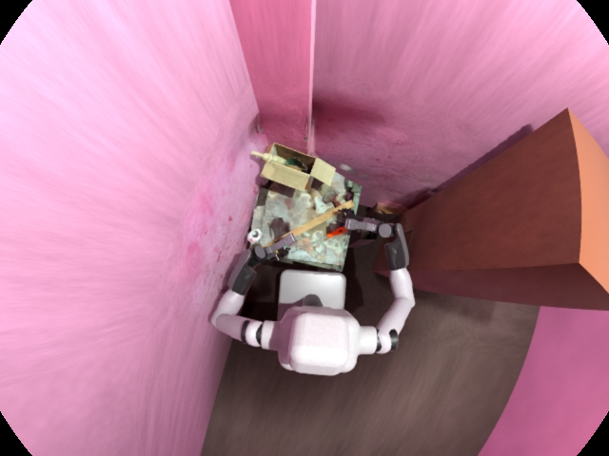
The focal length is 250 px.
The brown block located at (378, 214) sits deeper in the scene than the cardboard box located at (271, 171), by 2.3 ft.
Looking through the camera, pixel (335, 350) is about 1.7 ft away.
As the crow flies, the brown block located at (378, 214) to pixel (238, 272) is 4.0 ft.
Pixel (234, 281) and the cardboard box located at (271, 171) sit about 1.7 ft from each other.
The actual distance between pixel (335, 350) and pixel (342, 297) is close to 4.0 ft.
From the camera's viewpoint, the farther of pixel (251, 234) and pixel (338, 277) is pixel (338, 277).
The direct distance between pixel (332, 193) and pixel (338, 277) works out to 2.3 ft.
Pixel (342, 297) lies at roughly 5.6 ft from the camera.
